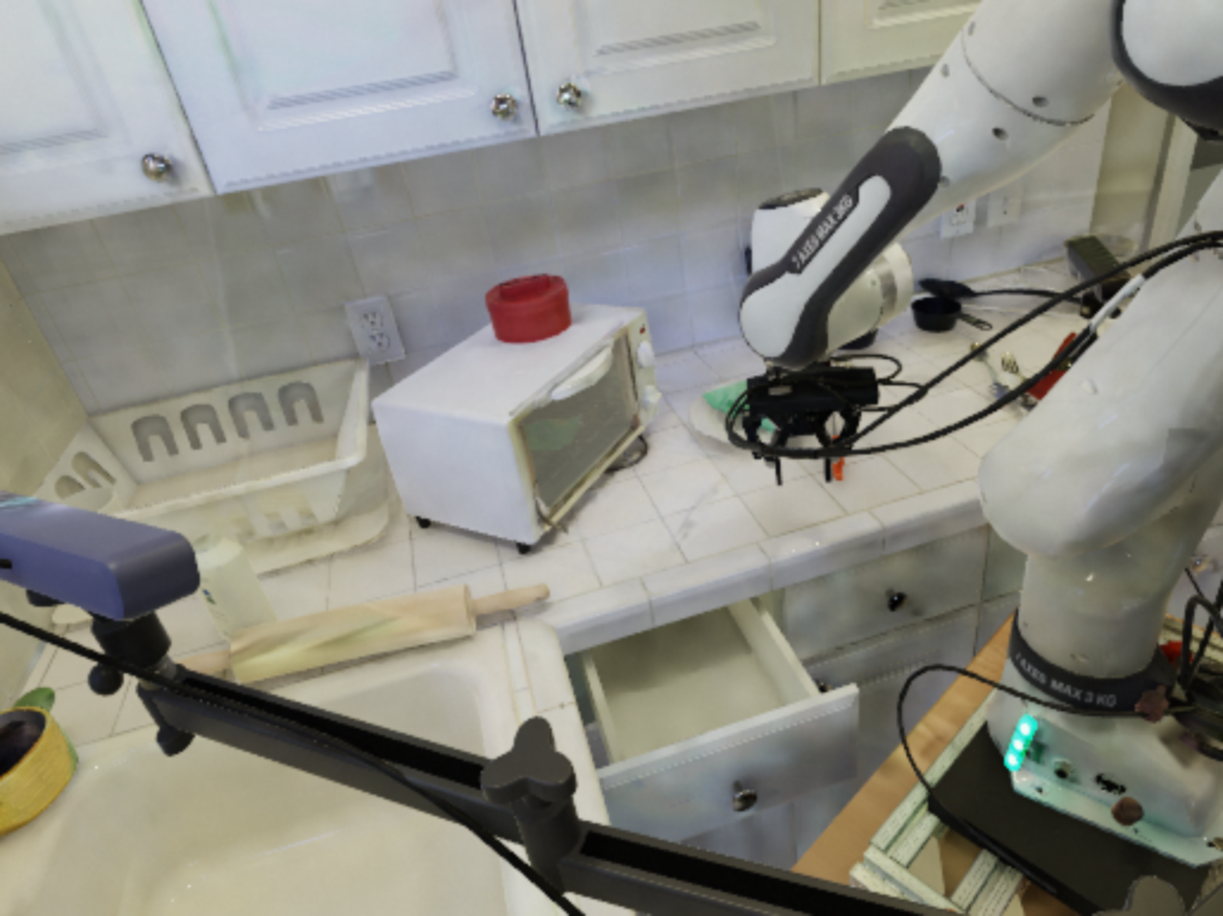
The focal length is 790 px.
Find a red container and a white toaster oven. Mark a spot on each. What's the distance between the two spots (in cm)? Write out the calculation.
Red container: pixel (538, 315), depth ≈ 110.8 cm
White toaster oven: pixel (531, 441), depth ≈ 98.2 cm
Difference across the image ≈ 17.8 cm
Depth difference = 110.8 − 98.2 = 12.6 cm
Straight-line distance = √(difference across the image² + depth difference²) = √(17.8² + 12.6²) = 21.8 cm
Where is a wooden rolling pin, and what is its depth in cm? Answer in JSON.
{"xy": [441, 607], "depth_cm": 89.0}
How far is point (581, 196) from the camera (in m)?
1.326
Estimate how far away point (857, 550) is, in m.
1.002
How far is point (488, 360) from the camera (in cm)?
109.2
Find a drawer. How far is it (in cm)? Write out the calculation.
Position in the image: (938, 584)
Opposite edges: (783, 627), (984, 561)
Size in the image = √((984 − 783)² + (627 − 561)²) = 212 px
True size ≈ 30.3 cm
Distance from the camera = focal length × true size / size in the image = 790 × 30.3 / 212 = 112.9 cm
